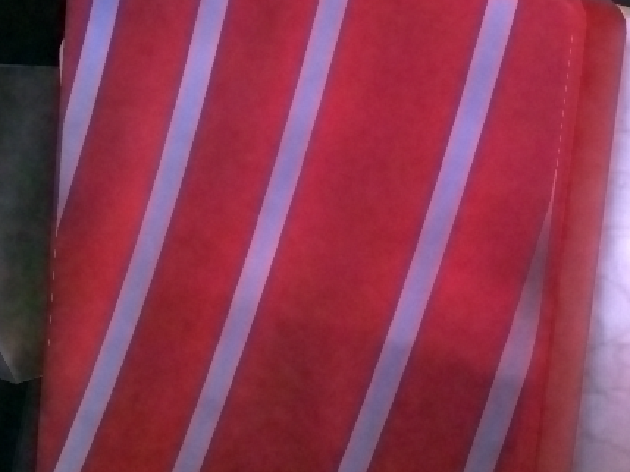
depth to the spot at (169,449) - 0.081 meters
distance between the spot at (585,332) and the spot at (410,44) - 0.017 meters
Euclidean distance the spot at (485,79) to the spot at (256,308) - 0.016 meters
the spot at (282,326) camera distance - 0.078 meters
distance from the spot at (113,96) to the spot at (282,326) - 0.014 meters
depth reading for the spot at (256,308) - 0.078 meters
